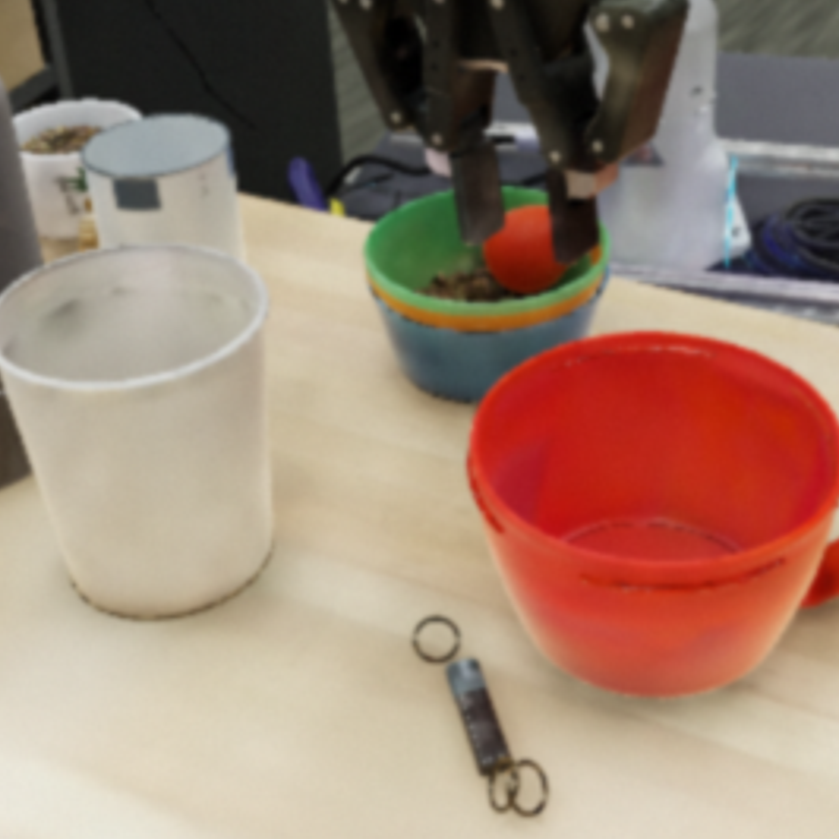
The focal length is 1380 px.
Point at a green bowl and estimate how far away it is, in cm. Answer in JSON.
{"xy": [398, 234], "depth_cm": 70.1}
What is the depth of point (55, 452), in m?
0.492
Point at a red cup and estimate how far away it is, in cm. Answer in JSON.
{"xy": [591, 509], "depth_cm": 58.1}
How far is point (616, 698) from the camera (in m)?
0.502
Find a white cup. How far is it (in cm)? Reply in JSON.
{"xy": [143, 443], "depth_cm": 48.6}
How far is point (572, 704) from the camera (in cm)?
49.9
